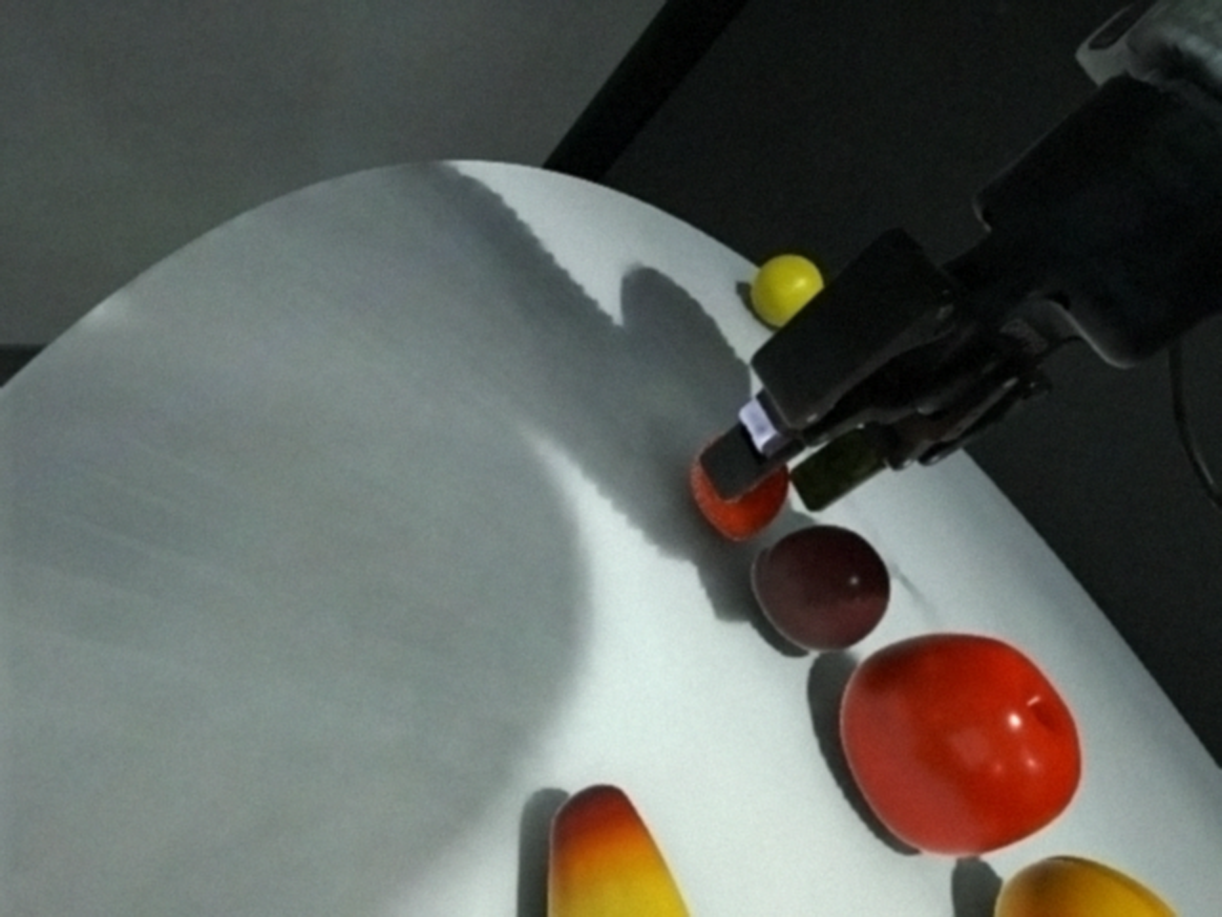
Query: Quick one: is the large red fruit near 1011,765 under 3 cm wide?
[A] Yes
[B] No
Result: B
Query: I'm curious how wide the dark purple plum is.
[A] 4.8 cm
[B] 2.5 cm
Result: A
